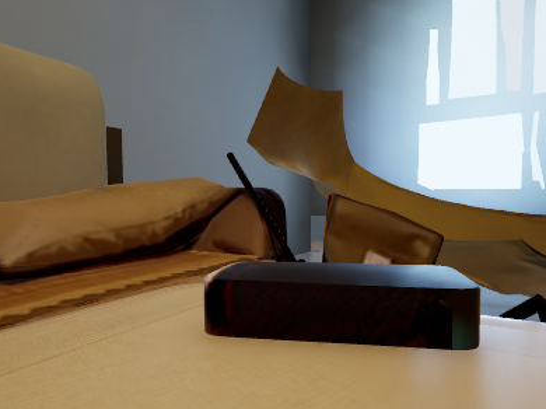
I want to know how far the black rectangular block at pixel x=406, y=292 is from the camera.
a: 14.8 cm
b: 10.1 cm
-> a
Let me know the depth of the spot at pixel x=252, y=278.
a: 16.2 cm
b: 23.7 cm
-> a
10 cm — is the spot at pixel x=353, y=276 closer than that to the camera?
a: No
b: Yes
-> a
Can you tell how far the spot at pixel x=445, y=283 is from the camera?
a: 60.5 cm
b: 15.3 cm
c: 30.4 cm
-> b
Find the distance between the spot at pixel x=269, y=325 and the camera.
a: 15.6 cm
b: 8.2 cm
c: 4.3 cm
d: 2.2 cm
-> a
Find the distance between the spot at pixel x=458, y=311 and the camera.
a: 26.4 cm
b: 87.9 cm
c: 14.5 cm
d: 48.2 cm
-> c
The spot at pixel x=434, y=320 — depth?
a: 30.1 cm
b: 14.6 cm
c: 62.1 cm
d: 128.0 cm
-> b
